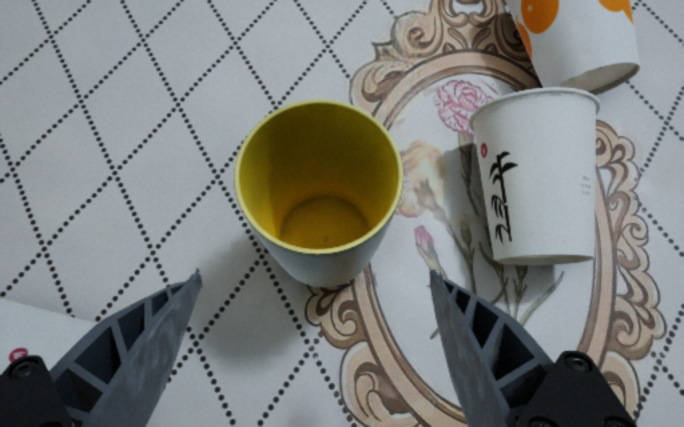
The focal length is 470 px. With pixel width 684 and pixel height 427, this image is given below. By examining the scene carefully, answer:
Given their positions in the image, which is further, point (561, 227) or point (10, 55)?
point (10, 55)

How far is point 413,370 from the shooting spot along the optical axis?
0.274m

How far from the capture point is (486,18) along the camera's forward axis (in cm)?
35.4

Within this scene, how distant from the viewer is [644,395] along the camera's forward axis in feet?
0.887

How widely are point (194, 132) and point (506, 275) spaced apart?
0.226 meters

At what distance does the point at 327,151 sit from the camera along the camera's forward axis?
0.251 metres

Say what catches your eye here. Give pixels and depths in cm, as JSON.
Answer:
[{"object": "white paper cup", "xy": [548, 156], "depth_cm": 24.9}]

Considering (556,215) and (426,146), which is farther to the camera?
(426,146)

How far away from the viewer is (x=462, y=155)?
12.51 inches

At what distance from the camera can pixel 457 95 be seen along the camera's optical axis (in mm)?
334

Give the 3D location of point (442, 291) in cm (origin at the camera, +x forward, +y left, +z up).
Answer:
(14.8, -3.2, -2.5)

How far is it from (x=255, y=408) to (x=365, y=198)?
0.446ft

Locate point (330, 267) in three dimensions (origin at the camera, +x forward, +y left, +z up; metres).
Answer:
(0.212, 0.005, -0.024)

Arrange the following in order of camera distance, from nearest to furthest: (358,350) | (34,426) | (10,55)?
1. (34,426)
2. (358,350)
3. (10,55)

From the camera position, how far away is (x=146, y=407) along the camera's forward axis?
0.126m

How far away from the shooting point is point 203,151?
12.51 inches

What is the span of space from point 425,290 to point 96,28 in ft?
1.000

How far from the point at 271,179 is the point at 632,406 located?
0.241 meters
